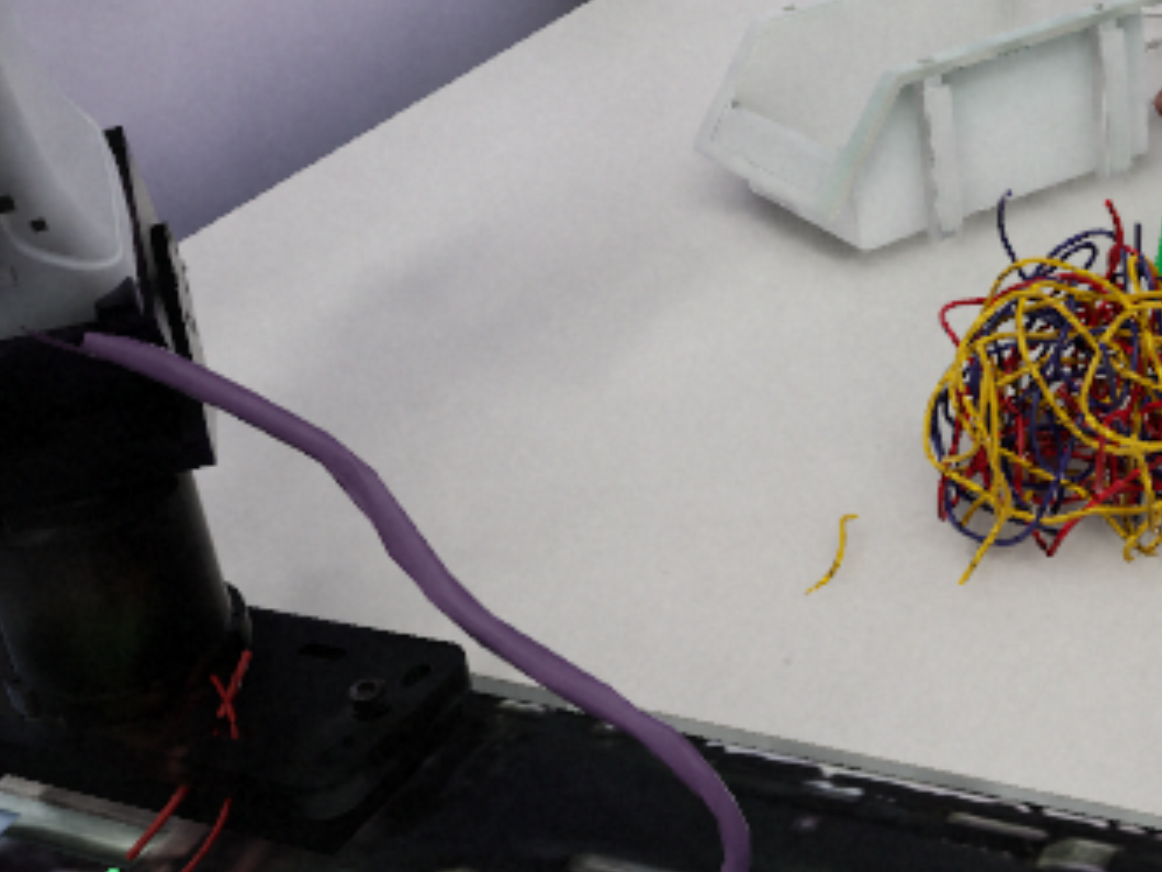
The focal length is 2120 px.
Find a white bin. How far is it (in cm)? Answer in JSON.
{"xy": [841, 96], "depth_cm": 97.7}
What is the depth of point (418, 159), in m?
1.071
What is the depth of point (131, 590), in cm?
58.1
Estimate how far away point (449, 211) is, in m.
0.999
